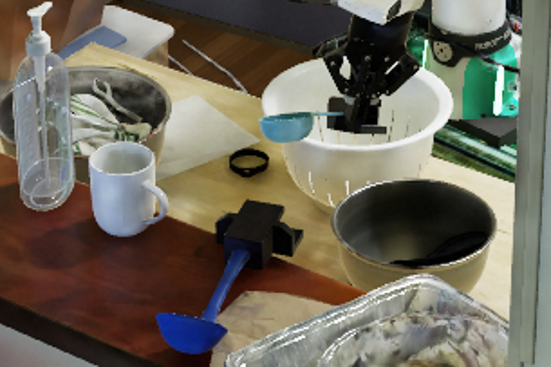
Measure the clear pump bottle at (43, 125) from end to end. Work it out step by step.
True size ≈ 20.6 cm
Edge pixels: (39, 56), (48, 209)
Size in pixels = sqrt((48 - 39)^2 + (209 - 56)^2) = 153 px
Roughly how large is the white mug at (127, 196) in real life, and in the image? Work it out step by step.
True size ≈ 11.9 cm
Edge pixels: (114, 142), (137, 233)
Size in pixels = sqrt((137 - 114)^2 + (233 - 142)^2) = 94 px
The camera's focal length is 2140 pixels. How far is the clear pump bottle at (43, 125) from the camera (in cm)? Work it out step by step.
Depth = focal length * true size / size in pixels = 2140 * 20.6 / 153 = 288.1 cm
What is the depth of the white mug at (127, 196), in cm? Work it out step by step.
Depth = focal length * true size / size in pixels = 2140 * 11.9 / 94 = 270.9 cm
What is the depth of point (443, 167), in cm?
312.3
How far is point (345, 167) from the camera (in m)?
2.920
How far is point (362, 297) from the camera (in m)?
2.461
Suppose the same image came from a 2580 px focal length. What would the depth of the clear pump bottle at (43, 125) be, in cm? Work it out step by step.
Depth = focal length * true size / size in pixels = 2580 * 20.6 / 153 = 347.4 cm
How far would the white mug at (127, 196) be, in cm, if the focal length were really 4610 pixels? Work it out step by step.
Depth = focal length * true size / size in pixels = 4610 * 11.9 / 94 = 583.6 cm
